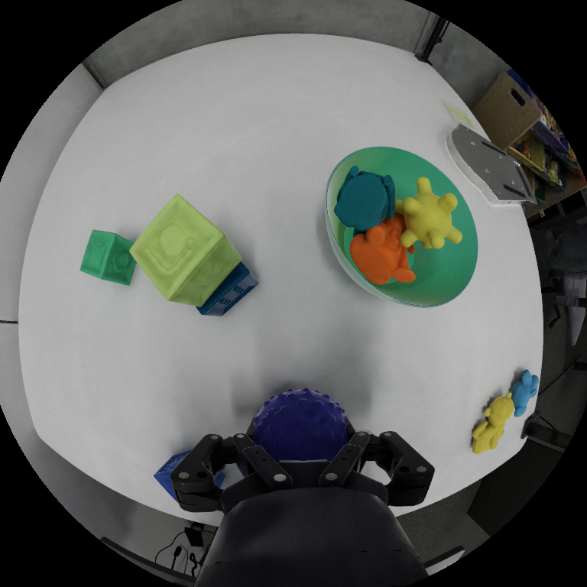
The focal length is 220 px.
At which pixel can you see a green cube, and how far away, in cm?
(102, 259), 17.6 cm

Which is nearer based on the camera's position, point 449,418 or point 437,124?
point 449,418

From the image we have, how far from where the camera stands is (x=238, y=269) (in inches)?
6.78

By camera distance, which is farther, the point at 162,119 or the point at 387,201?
the point at 162,119

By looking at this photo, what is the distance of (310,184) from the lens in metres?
0.240

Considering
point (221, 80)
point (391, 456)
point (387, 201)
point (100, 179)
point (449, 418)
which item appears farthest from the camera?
point (221, 80)

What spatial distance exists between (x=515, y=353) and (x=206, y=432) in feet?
1.550

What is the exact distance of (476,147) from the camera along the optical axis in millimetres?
237

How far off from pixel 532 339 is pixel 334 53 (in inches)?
30.98

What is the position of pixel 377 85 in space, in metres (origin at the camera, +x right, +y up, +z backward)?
(0.176, 0.433, -0.277)

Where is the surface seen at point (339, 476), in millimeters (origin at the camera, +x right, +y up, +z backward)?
(23, -90, -78)

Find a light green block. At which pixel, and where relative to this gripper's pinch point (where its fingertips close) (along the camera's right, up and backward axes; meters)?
[189,267], offset (-0.067, 0.137, 0.059)

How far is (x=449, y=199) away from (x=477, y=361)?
8.89 inches

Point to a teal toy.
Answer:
[377,196]

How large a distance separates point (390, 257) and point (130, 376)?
33.0cm

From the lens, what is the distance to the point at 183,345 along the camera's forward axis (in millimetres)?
216

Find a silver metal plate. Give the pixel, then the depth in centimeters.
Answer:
(482, 160), 23.3 centimeters

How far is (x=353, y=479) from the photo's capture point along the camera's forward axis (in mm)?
80

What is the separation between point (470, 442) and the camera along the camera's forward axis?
19.5 cm

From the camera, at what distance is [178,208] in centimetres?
12.4

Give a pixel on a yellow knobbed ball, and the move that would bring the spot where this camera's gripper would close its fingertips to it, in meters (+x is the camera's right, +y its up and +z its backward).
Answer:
(426, 220), offset (0.108, 0.183, 0.023)

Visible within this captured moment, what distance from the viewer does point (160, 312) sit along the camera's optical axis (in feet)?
0.723
